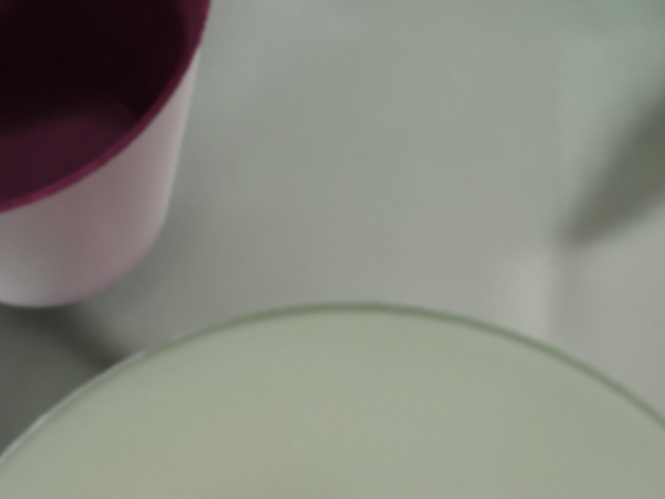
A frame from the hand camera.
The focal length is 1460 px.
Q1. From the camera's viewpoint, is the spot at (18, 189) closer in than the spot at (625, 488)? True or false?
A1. false

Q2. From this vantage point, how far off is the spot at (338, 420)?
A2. 11.8 cm

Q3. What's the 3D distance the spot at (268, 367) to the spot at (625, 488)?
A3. 3.0 cm

